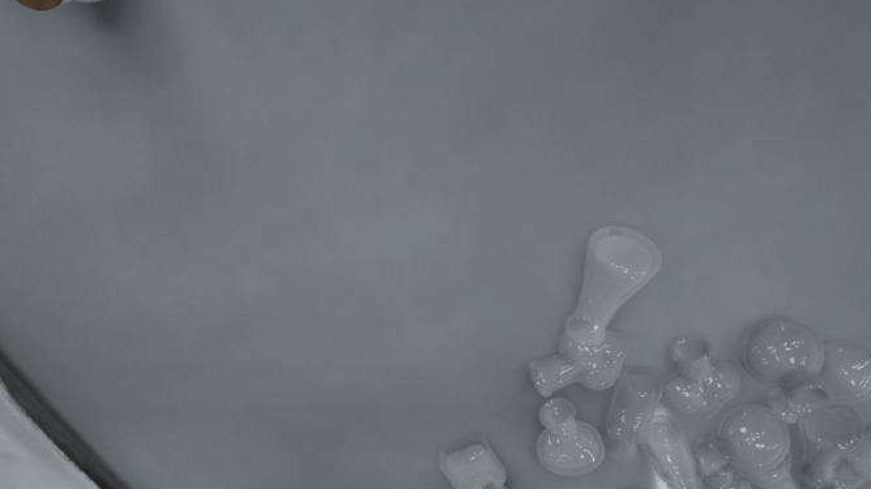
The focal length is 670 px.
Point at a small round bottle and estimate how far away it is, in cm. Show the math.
Position in the image: (780, 344)
Edges: (775, 315), (792, 412)
Apparent size = √((792 - 775)² + (412 - 315)²) = 98 px
Real size ≈ 2.3 cm
Distance from the camera = focal length × real size / apparent size = 670 × 2.3 / 98 = 15.7 cm
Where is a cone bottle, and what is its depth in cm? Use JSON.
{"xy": [610, 256], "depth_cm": 14.0}
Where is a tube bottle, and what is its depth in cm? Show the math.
Position in the image: (675, 467)
Edges: (653, 466), (689, 448)
Apparent size = √((689 - 653)² + (466 - 448)²) = 40 px
Real size ≈ 1.1 cm
Distance from the camera = focal length × real size / apparent size = 670 × 1.1 / 40 = 18.4 cm
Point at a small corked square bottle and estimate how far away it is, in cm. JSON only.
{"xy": [468, 466], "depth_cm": 19.1}
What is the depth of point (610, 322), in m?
0.17
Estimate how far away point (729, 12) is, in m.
0.12
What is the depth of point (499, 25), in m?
0.12
